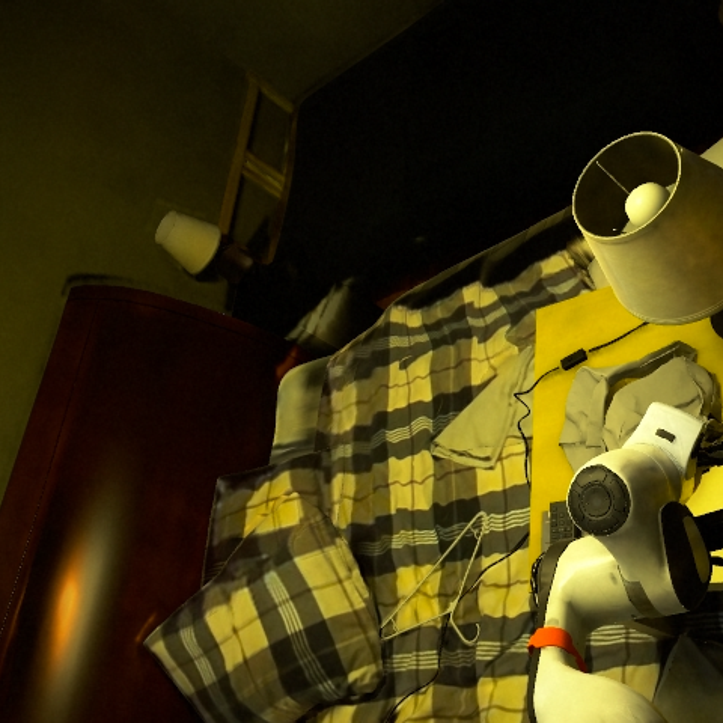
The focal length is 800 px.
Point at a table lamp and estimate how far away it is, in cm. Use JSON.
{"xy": [686, 277], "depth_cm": 99.5}
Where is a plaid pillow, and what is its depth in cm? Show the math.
Location: (219, 651)
Edge pixels: (198, 713), (358, 568)
Size in pixels = √((358 - 198)² + (713 - 568)²) = 216 px
Actual size ≈ 60.1 cm
Distance from the camera = focal length · actual size / size in pixels = 800 · 60.1 / 216 = 222.6 cm
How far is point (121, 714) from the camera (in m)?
2.23
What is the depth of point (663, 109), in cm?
243.4
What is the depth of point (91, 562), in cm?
236.4
